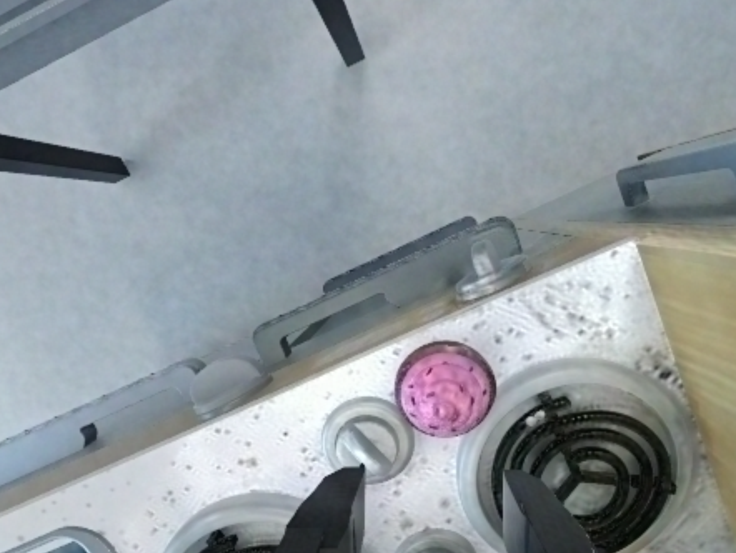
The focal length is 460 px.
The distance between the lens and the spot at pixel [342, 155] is 845 mm.
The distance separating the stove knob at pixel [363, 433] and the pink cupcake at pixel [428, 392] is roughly 65 mm.
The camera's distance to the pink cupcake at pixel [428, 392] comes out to 205 mm.
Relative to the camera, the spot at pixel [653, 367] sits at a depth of 237 mm.
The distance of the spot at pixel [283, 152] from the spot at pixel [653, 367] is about 738 mm.
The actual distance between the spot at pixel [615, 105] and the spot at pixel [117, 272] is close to 943 mm.
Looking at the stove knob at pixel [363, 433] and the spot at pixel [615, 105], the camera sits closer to the stove knob at pixel [363, 433].
